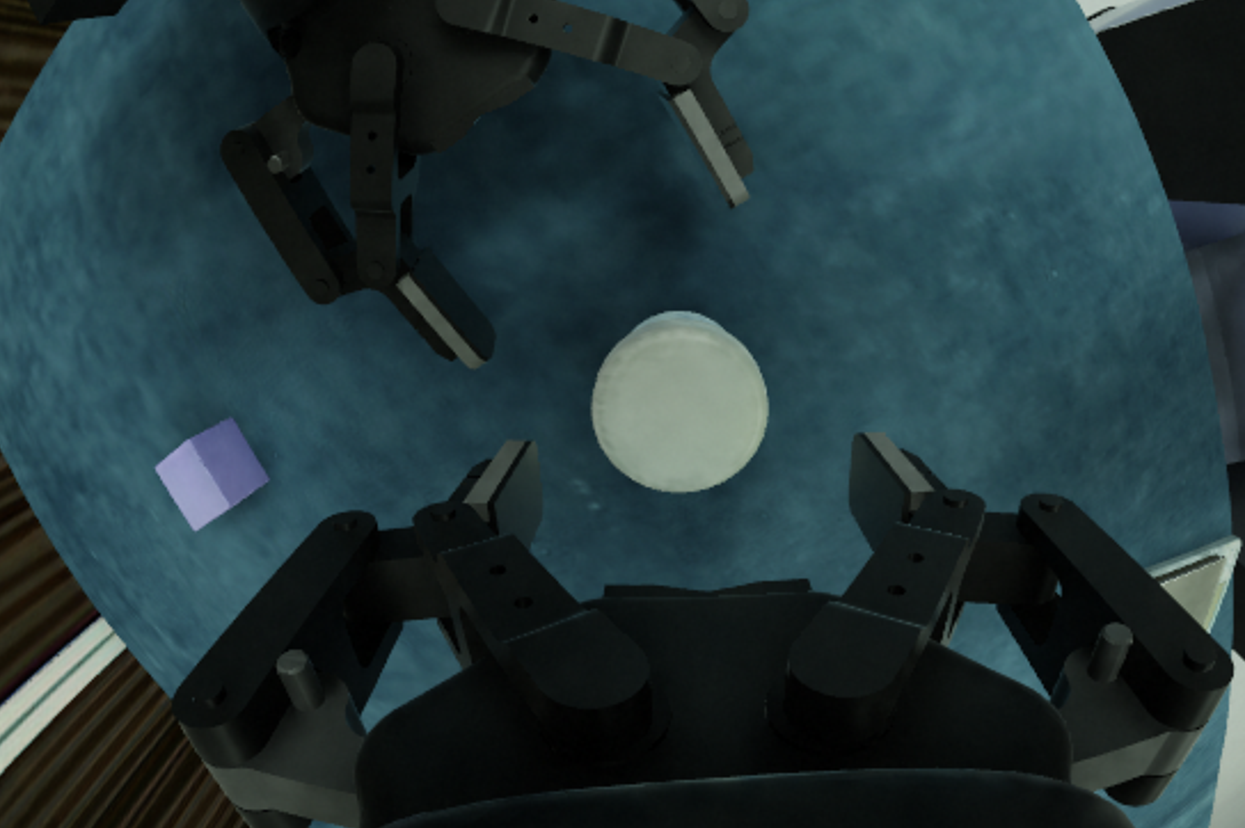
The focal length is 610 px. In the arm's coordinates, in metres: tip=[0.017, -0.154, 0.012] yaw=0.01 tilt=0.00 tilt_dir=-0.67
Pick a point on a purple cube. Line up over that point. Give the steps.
Purple cube: at (207, 481)
Where the gripper would land: (692, 425)
Gap right in the picture ≈ -0.213 m
Gap up in the picture ≈ -0.038 m
Picture right, in the arm's axes = (cos(yaw), sin(yaw)) = (cos(0.01), sin(0.01)) = (1.000, 0.010)
Picture up, in the arm's axes = (-sin(yaw), cos(yaw)) = (-0.010, 1.000)
Move = gap right × picture right + gap up × picture up = -0.213 × (1.000, 0.010) + (-0.038) × (-0.010, 1.000) = (-0.213, -0.040) m
New position = tip + move = (0.017, -0.154) + (-0.213, -0.040) = (-0.196, -0.194) m
Length of the move = √((-0.213)² + (-0.040)²) = 0.217 m
Lined up before moving (within 0.02 m)? 0.217 ≥ 0.02, so no
